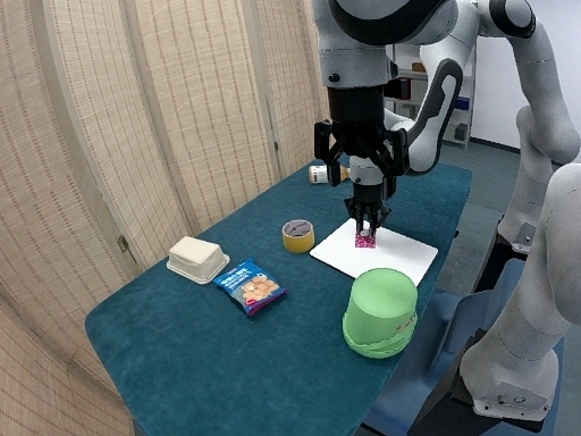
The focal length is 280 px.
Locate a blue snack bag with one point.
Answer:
(252, 288)

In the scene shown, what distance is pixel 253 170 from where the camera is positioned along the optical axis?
4.066 feet

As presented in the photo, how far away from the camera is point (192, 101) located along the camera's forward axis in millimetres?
1015

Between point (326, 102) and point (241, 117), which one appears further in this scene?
point (326, 102)

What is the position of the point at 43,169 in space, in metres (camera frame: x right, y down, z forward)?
(-0.632, -0.124, 0.524)

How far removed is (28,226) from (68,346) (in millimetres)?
481

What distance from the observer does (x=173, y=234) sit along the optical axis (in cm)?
105.2

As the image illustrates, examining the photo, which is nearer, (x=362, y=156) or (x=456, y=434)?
(x=362, y=156)

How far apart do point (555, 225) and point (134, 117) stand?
1.104 meters

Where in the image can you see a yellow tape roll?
[302, 229]

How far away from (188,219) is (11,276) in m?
0.799

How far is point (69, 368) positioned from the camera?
0.731m

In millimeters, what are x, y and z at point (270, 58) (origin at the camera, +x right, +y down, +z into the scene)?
(-86, -690, 1092)

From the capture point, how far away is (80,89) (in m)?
0.549

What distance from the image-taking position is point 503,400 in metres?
0.301

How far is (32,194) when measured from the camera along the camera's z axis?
1.727 ft

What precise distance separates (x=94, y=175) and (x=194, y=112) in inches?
21.40

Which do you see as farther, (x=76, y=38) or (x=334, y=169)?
(x=76, y=38)

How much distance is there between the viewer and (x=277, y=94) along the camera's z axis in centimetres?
118.0
